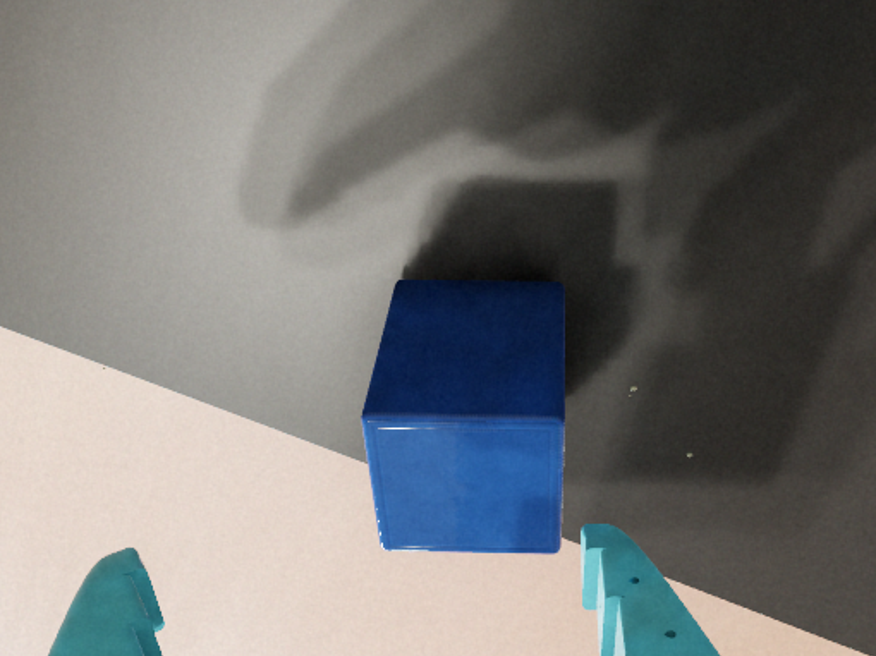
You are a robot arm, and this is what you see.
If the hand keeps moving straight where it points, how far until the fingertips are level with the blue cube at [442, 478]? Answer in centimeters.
0.6 centimeters.
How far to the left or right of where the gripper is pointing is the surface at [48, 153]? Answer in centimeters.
6.6 centimeters left.
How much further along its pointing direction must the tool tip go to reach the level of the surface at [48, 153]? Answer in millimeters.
42 millimeters.
